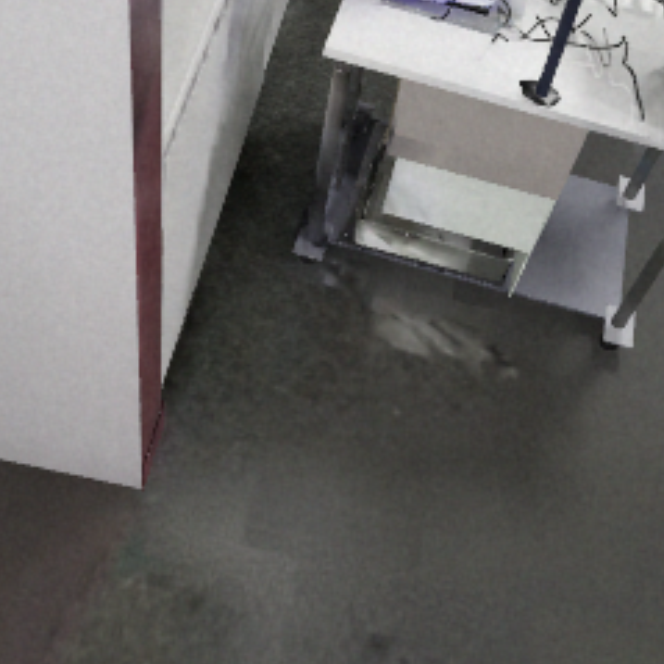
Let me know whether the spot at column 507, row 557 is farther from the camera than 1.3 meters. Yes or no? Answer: yes
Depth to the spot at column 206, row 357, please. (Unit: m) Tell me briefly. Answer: Depth: 2.40 meters.
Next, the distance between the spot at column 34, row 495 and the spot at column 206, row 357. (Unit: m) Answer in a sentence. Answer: My estimate is 0.50 meters.
